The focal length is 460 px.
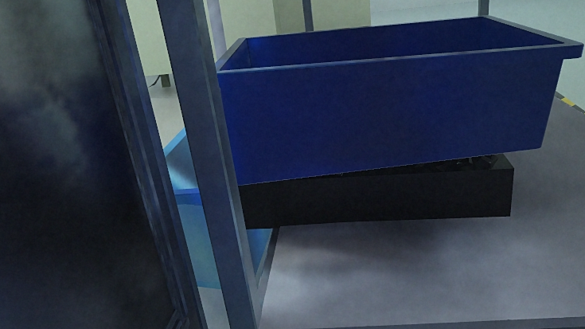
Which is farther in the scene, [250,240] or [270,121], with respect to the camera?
[250,240]

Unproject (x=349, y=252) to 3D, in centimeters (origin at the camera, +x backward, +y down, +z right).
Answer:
(-62.6, 12.0, 7.9)

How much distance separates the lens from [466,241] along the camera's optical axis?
617 millimetres

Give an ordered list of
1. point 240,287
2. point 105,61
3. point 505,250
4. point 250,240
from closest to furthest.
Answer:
1. point 105,61
2. point 240,287
3. point 505,250
4. point 250,240

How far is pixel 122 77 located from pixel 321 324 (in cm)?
33.0

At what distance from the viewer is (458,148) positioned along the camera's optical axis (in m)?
0.551

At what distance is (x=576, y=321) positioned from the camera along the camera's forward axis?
478 millimetres

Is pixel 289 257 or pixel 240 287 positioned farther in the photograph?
pixel 289 257

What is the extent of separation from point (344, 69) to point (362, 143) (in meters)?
0.100

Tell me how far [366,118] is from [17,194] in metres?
0.360

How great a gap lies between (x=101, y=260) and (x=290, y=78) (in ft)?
0.856

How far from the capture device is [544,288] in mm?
518

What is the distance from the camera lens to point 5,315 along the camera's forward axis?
277mm

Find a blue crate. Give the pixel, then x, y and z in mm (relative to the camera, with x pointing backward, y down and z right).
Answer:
[368,119], at (-530, -52, 88)

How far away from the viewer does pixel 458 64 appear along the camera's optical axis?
480 millimetres

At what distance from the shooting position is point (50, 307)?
1.037 ft

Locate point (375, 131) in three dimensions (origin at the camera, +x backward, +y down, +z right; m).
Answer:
(-0.537, -0.038, 0.097)

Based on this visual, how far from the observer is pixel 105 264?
0.384m
